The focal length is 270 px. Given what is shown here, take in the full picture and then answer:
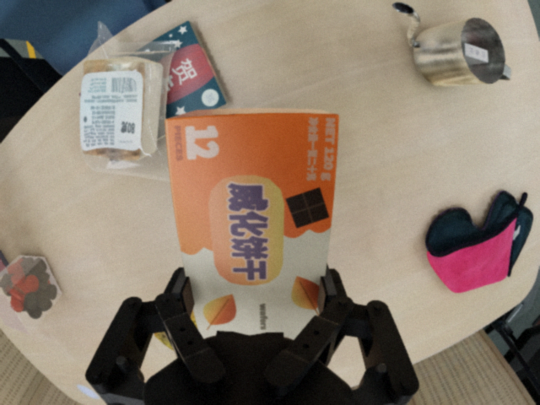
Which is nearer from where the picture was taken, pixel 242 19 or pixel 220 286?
pixel 220 286

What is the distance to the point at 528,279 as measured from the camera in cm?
35.8

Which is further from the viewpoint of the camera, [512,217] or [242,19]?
[512,217]

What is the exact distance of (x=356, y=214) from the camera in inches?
11.64

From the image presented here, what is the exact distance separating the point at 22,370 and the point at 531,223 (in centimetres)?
165.3

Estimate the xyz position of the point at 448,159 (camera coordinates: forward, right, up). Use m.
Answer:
(0.271, 0.218, 0.052)

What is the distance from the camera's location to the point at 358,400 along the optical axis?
0.263ft

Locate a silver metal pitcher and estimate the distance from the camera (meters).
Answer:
(436, 50), 0.186 meters

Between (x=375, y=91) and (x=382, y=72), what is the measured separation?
0.076 ft

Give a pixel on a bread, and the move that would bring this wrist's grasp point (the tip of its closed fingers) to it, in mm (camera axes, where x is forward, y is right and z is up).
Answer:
[112,116], offset (11, -122, 118)

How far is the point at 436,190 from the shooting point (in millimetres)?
285

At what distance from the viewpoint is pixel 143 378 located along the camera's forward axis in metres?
0.093

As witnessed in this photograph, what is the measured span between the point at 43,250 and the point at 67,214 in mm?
110

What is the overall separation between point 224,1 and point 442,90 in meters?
0.256

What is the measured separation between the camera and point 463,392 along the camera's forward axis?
2.184 ft

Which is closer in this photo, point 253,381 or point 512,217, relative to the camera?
point 253,381

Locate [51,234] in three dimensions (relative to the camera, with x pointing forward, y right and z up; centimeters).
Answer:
(30.6, -33.1, -4.8)

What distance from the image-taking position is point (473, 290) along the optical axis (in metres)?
0.353

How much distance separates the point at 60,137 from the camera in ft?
0.838

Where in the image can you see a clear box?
(32, 292)
